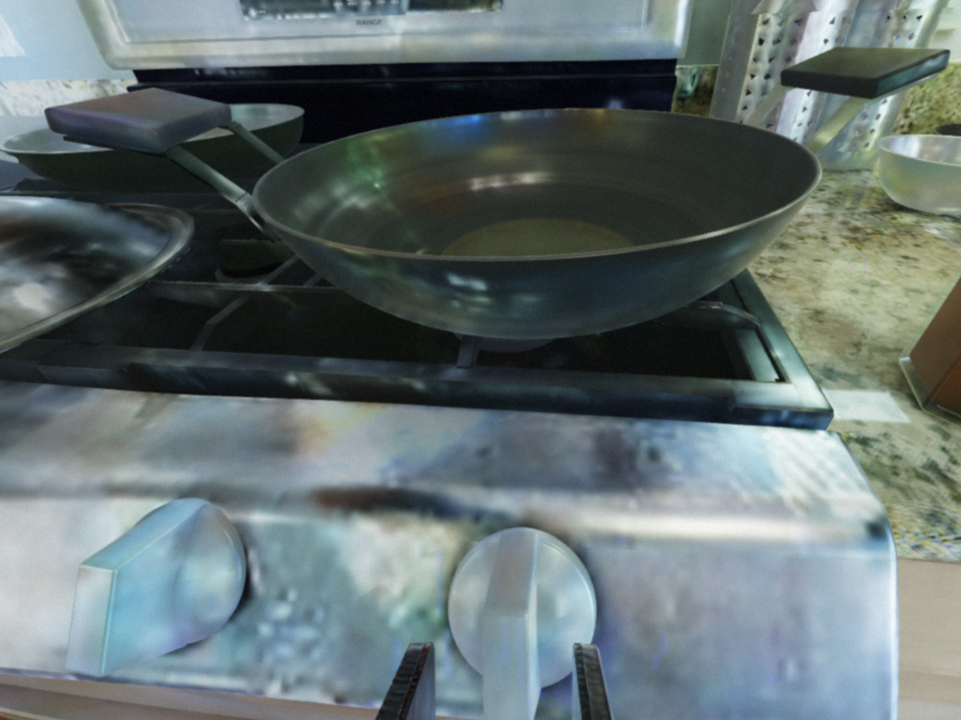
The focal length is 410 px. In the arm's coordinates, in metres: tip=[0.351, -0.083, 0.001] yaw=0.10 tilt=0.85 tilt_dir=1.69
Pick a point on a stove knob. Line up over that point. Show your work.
Stove knob: at (544, 587)
Going straight down, the gripper lands at: (508, 696)
Gap right in the image ~ 0.010 m
Gap up in the image ~ 0.027 m
Image right, in the arm's axes = (cos(yaw), sin(yaw)) = (cos(0.10), sin(0.10)) = (0.995, 0.100)
Image up, in the arm's axes = (-sin(yaw), cos(yaw)) = (-0.100, 0.995)
Move = gap right * image right + gap up * image up = 0.010 * (0.995, 0.100) + 0.027 * (-0.100, 0.995) = (0.007, 0.028) m
Goal = tip + move = (0.351, -0.083) + (0.007, 0.028) = (0.358, -0.055) m
Length of the move = sqrt(0.007**2 + 0.028**2) = 0.029 m
Already lined up (within 0.02 m)? 0.029 >= 0.02, so no
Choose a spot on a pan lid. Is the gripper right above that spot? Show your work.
Pan lid: at (59, 281)
Going straight down, the gripper lands at: (508, 696)
Gap right in the image ~ -0.252 m
Gap up in the image ~ 0.168 m
Image right, in the arm's axes = (cos(yaw), sin(yaw)) = (cos(0.10), sin(0.10)) = (0.995, 0.100)
Image up, in the arm's axes = (-sin(yaw), cos(yaw)) = (-0.100, 0.995)
Move = gap right * image right + gap up * image up = -0.252 * (0.995, 0.100) + 0.168 * (-0.100, 0.995) = (-0.268, 0.142) m
Goal = tip + move = (0.351, -0.083) + (-0.268, 0.142) = (0.083, 0.059) m
Length of the move = sqrt((-0.268)**2 + 0.142**2) = 0.303 m
Lined up (within 0.02 m)? 0.303 >= 0.02, so no
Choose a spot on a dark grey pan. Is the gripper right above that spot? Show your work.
Dark grey pan: at (381, 215)
Going straight down, the gripper lands at: (508, 696)
Gap right in the image ~ -0.094 m
Gap up in the image ~ 0.235 m
Image right, in the arm's axes = (cos(yaw), sin(yaw)) = (cos(0.10), sin(0.10)) = (0.995, 0.100)
Image up, in the arm's axes = (-sin(yaw), cos(yaw)) = (-0.100, 0.995)
Move = gap right * image right + gap up * image up = -0.094 * (0.995, 0.100) + 0.235 * (-0.100, 0.995) = (-0.117, 0.224) m
Goal = tip + move = (0.351, -0.083) + (-0.117, 0.224) = (0.234, 0.141) m
Length of the move = sqrt((-0.117)**2 + 0.224**2) = 0.253 m
Lined up (within 0.02 m)? 0.253 >= 0.02, so no
